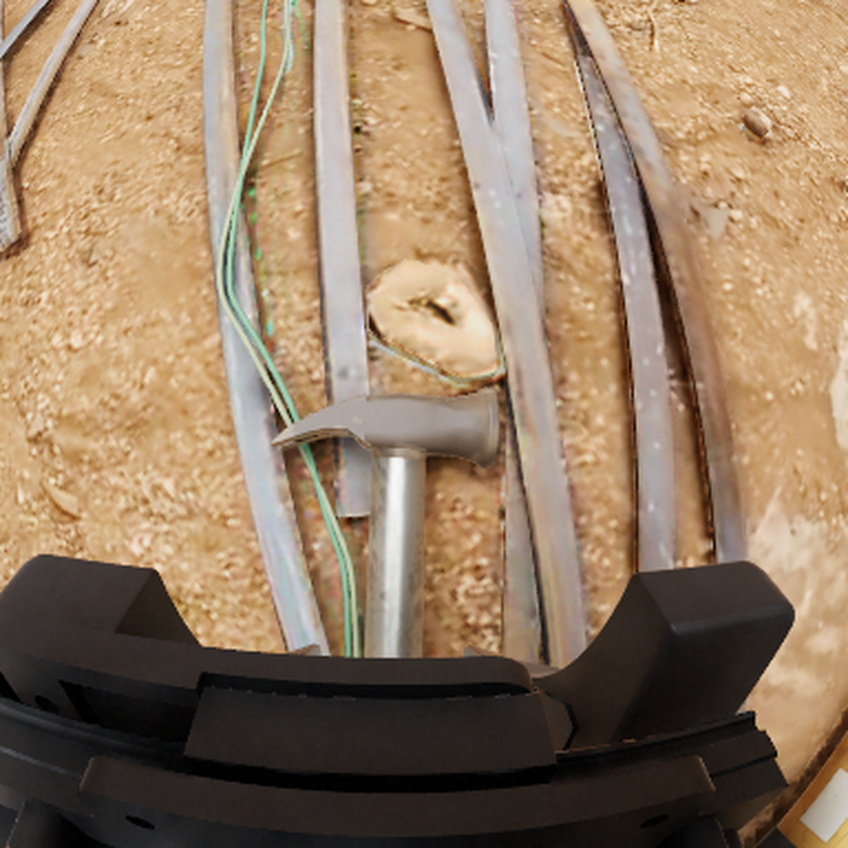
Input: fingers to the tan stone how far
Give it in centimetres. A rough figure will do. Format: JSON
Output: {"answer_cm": 13}
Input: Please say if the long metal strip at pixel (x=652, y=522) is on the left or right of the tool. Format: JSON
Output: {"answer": "right"}
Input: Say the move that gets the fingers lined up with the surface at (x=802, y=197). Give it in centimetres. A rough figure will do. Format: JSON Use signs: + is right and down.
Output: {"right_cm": 26, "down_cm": -17}
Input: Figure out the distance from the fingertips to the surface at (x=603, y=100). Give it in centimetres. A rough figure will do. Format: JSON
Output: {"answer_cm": 29}
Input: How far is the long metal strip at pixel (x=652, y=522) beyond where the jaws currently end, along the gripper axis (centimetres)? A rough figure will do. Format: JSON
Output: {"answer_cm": 6}
